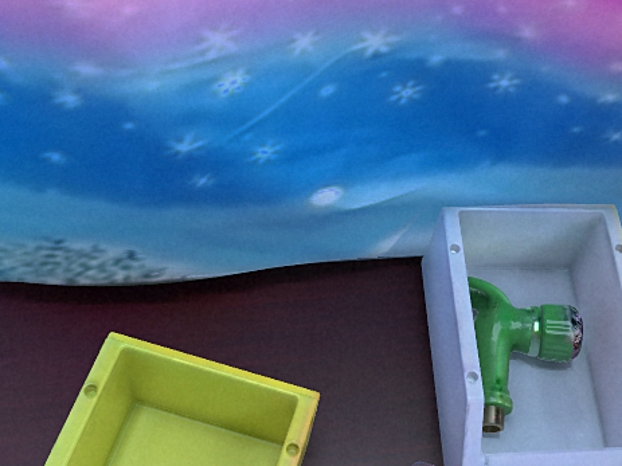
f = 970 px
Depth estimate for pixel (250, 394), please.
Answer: Roughly 55.8 centimetres.
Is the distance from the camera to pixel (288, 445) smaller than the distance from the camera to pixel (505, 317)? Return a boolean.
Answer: True
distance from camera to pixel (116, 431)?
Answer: Roughly 59.7 centimetres.
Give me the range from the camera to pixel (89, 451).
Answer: Roughly 55.0 centimetres.
